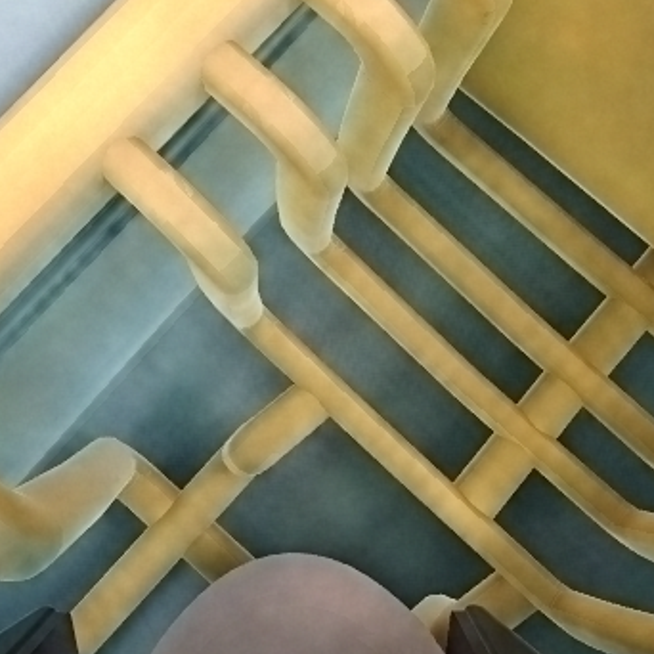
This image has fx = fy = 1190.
Which one's further back, point 295,595 or point 383,29?
Answer: point 295,595
Depth reading at point 433,41? Report lengths in inches.
Answer: 3.5 inches
Find the depth of point 150,305. Report lengths in inches.
Answer: 4.5 inches
I'm wondering how far point 433,41 is from point 150,305. Report lengths in inches.
Answer: 1.6 inches
When you look at this picture and think about how far things are from the camera, which would you say is nearer, point 77,130 or point 610,500?
Answer: point 77,130
How far into the scene is point 259,461, counting from the camera? Report lengths in inches.
Answer: 4.4 inches
